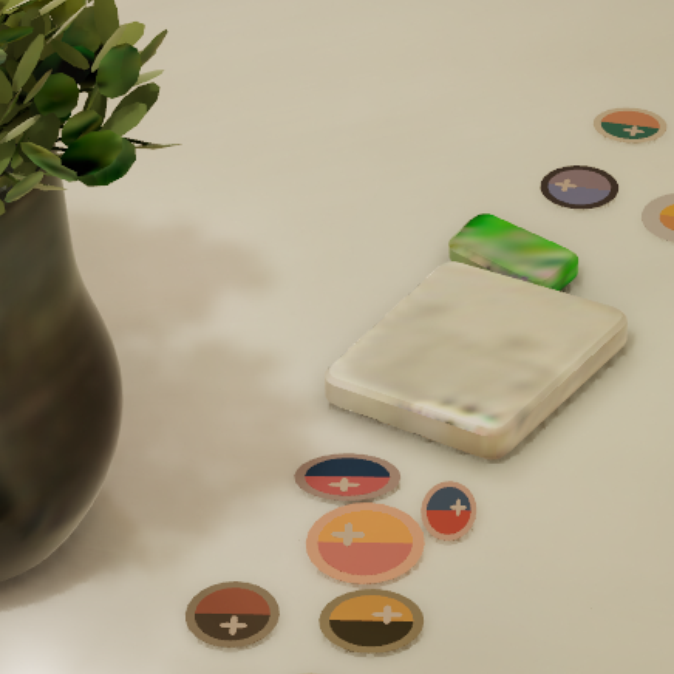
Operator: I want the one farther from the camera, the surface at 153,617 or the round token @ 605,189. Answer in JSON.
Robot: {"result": "round token @ 605,189"}
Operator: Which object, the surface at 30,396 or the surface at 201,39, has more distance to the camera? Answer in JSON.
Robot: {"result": "surface at 201,39"}
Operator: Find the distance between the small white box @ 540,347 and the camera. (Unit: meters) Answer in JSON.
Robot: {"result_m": 2.07}
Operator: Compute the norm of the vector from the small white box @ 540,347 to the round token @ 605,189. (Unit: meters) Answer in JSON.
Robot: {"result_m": 0.20}
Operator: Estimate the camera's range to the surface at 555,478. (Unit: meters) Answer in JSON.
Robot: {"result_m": 2.01}
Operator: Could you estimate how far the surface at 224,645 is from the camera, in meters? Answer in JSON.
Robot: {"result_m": 1.90}
